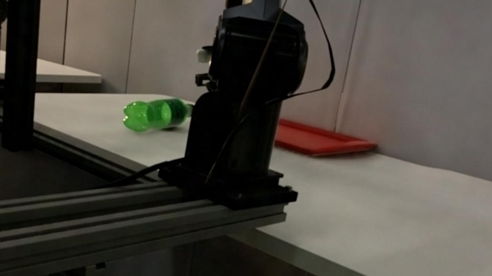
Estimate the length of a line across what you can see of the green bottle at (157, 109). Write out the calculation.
Real size ≈ 6.1 cm
Edges: (157, 99), (159, 128)
Size in the image = sqrt((159 - 157)^2 + (128 - 99)^2) = 29 px
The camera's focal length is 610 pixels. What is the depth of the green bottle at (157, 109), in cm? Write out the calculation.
Distance from the camera = focal length * real size / size in the image = 610 * 6.1 / 29 = 128.3 cm
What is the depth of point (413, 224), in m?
0.840
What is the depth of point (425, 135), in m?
1.289
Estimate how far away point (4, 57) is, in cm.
224.0
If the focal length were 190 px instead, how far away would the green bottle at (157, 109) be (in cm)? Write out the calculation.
Distance from the camera = focal length * real size / size in the image = 190 * 6.1 / 29 = 40.0 cm
